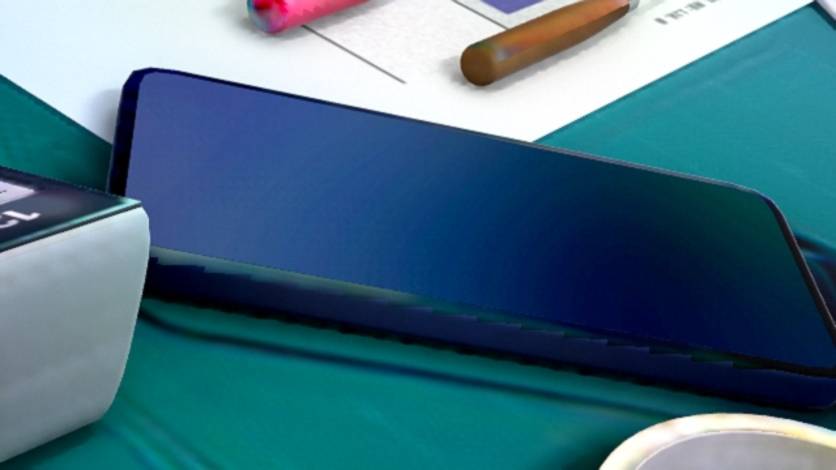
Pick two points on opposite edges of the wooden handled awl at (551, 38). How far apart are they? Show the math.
Physical span ≈ 1.1 cm
Edge pixels: (541, 15), (558, 53)
Apparent span = √((558 - 541)² + (53 - 15)²) = 42 px
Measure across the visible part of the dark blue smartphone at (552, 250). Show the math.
Physical span ≈ 15.3 cm
Edge pixels: (108, 171), (822, 298)
Apparent span = √((822 - 108)² + (298 - 171)²) = 725 px
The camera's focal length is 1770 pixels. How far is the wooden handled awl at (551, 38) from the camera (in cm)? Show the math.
Depth = focal length × physical span / apparent span = 1770 × 1.1 / 42 = 46.4 cm
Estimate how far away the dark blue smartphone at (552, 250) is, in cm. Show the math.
Depth = focal length × physical span / apparent span = 1770 × 15.3 / 725 = 37.4 cm
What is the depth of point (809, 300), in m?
0.38
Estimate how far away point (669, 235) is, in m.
0.39
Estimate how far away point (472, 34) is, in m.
0.47
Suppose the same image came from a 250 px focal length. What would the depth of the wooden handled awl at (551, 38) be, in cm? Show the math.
Depth = focal length × physical span / apparent span = 250 × 1.1 / 42 = 6.5 cm
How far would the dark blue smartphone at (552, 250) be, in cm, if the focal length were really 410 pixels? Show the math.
Depth = focal length × physical span / apparent span = 410 × 15.3 / 725 = 8.7 cm
